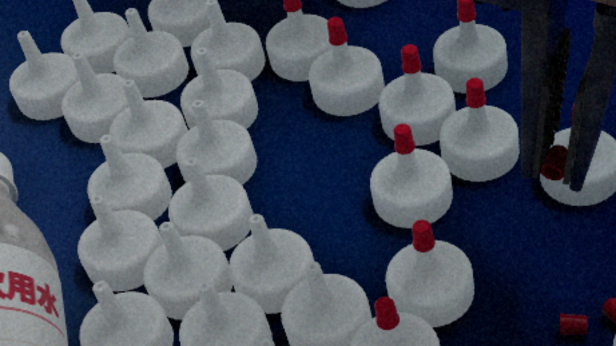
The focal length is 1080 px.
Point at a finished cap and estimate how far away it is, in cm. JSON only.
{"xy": [425, 189], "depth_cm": 43.2}
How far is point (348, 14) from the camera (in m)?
0.529
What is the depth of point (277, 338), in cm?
41.3
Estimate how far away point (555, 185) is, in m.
0.433
